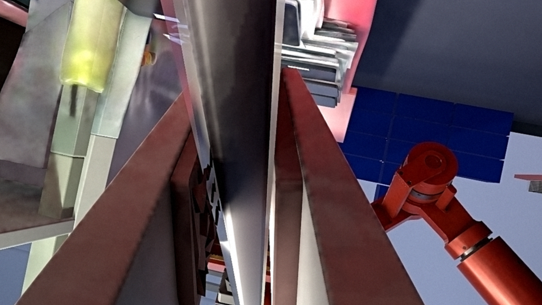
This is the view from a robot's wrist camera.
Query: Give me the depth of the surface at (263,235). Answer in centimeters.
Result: 8
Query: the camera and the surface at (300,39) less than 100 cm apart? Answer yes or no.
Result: yes
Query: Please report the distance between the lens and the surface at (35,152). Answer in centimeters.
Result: 73
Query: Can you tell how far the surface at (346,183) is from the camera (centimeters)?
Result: 5
